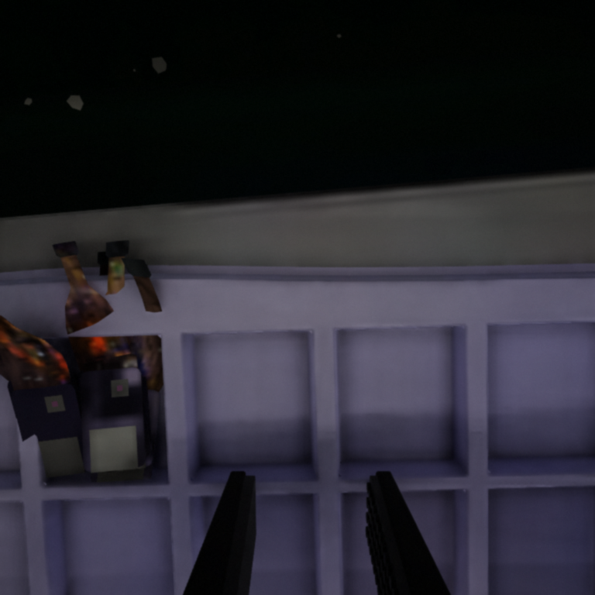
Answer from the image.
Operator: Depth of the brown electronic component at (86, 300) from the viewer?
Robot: 191 mm
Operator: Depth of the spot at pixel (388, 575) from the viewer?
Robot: 124 mm
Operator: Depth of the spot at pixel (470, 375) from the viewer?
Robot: 194 mm
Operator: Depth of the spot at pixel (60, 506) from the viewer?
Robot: 211 mm
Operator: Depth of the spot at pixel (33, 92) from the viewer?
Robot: 209 mm
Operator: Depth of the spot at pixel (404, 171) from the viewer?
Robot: 210 mm
